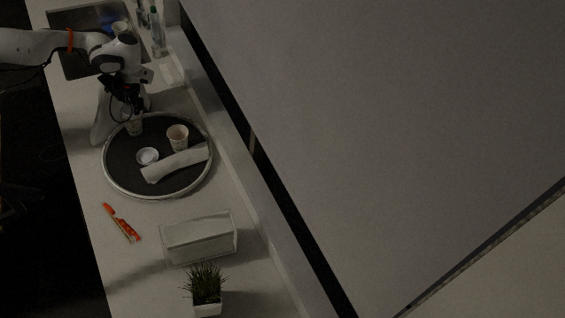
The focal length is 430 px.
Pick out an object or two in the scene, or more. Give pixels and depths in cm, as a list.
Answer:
- clear box [175, 261]: 153.4 cm
- white paper towel sheet [200, 155]: 181.6 cm
- green potted plant [205, 293]: 136.3 cm
- folded paper towels [196, 228]: 148.2 cm

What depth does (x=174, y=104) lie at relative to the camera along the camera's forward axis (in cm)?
202.4

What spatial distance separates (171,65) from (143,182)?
2.357 feet

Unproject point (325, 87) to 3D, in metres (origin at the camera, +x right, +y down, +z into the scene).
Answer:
(0.101, -0.169, 1.005)

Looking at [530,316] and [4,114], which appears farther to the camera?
[4,114]

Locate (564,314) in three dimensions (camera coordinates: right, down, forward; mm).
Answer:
(348, 192, 526)

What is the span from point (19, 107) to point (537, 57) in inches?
128.55

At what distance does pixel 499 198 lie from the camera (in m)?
0.635

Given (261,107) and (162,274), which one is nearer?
(261,107)

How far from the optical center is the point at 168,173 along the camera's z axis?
175.4 centimetres

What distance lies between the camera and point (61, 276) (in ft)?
7.705

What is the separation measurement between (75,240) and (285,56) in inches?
76.58

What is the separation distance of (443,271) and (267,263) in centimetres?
91.0

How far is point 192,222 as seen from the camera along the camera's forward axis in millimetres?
1495

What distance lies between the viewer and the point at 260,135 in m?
1.541

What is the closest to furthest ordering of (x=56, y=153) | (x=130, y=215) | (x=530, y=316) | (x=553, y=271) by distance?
(x=553, y=271), (x=530, y=316), (x=130, y=215), (x=56, y=153)

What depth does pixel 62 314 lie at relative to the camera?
7.351 ft

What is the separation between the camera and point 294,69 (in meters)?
1.125
